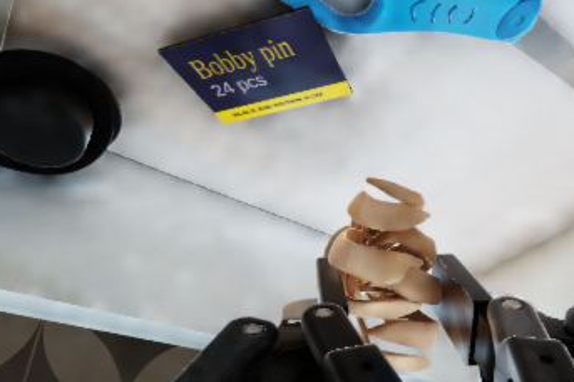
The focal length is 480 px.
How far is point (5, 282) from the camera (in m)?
0.144
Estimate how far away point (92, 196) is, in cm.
17.6
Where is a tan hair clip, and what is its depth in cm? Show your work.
Location: (353, 252)
Endpoints: (369, 177), (392, 343)
Size in the image = √((392 − 369)² + (343 − 177)²) = 168 px
Physical size ≈ 5.4 cm
Depth = focal length × physical size / size in the image = 480 × 5.4 / 168 = 15.4 cm
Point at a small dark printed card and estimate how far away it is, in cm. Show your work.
Location: (215, 64)
Endpoints: (192, 89), (331, 49)
Size in the image = √((331 − 192)² + (89 − 49)²) = 145 px
Physical size ≈ 4.9 cm
Depth = focal length × physical size / size in the image = 480 × 4.9 / 145 = 16.2 cm
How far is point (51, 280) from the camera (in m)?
0.152
